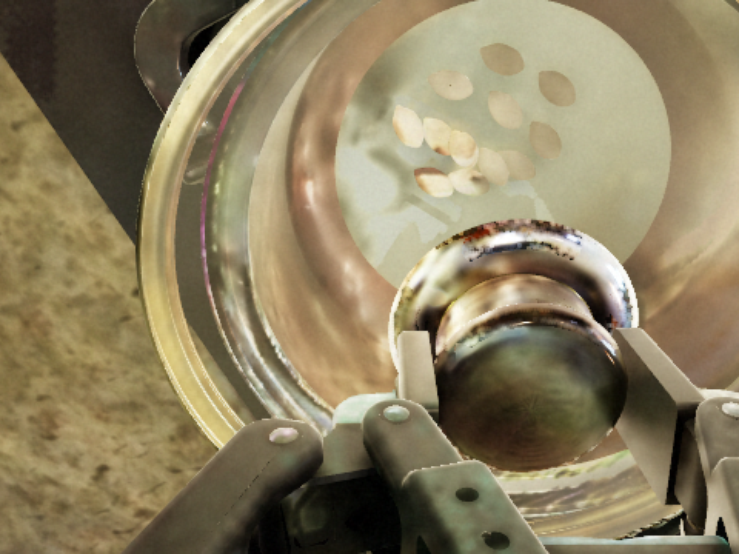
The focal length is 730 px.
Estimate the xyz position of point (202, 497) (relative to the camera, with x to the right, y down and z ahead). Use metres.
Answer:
(-0.023, 0.030, 0.100)

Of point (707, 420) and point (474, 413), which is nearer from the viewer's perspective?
point (707, 420)

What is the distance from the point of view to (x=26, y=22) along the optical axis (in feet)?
1.055

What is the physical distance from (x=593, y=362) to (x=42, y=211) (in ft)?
0.987

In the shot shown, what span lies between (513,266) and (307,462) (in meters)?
0.075

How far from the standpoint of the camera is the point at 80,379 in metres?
0.408

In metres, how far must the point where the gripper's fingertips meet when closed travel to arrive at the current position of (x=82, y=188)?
0.262

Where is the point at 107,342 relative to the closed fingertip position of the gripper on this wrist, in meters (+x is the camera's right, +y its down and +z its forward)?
(-0.174, 0.014, 0.228)

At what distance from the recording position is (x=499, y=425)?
15.4 cm

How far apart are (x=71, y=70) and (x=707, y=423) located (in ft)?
1.005

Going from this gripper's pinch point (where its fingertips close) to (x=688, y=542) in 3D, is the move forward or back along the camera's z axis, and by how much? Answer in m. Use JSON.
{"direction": "back", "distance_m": 0.075}

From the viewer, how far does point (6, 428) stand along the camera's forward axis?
1.397ft

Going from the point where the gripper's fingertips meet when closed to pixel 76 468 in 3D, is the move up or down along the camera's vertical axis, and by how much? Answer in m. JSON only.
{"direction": "down", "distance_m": 0.092}

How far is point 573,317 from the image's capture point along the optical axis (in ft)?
0.480

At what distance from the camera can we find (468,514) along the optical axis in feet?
0.289

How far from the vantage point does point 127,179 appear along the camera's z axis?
0.352m

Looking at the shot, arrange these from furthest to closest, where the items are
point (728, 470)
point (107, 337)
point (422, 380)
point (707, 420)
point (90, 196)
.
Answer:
1. point (107, 337)
2. point (90, 196)
3. point (422, 380)
4. point (707, 420)
5. point (728, 470)

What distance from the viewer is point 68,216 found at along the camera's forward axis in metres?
0.363

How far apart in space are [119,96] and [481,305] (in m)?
0.239

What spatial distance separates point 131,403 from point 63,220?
0.366ft

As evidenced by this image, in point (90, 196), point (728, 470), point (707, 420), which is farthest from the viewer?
point (90, 196)

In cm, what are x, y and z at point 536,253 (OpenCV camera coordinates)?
(3.8, -0.5, 16.3)

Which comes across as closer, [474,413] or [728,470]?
[728,470]

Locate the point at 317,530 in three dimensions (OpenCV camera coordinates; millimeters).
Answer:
(-8, 40, 116)

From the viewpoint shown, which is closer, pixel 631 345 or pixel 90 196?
pixel 631 345

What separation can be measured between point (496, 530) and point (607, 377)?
0.073 m

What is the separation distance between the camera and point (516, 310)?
0.147 m
